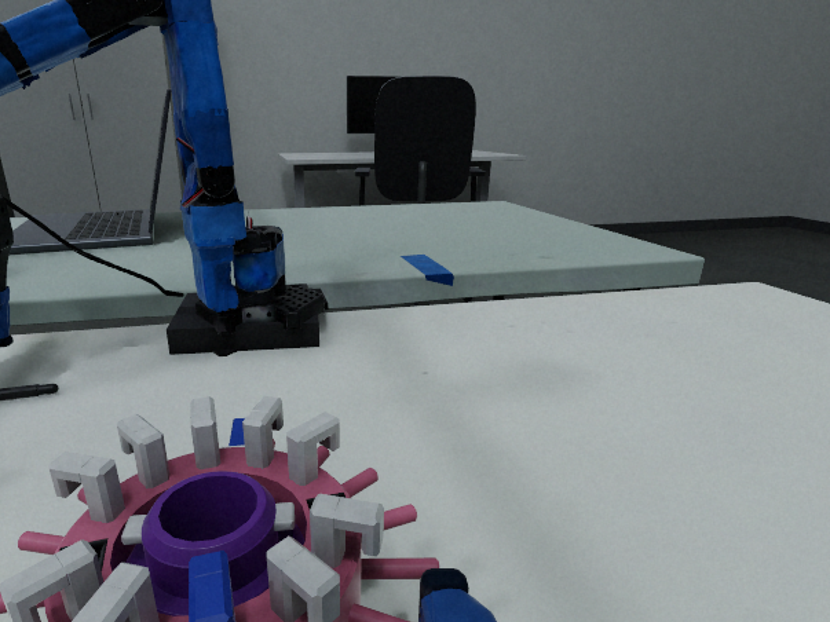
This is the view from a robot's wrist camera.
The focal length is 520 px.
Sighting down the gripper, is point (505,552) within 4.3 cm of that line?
no
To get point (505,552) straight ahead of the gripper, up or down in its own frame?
down
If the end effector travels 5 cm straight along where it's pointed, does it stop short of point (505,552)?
yes
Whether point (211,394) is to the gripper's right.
no
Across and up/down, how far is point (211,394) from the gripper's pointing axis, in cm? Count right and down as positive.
-10.1, 4.8
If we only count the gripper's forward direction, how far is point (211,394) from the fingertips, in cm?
23.6
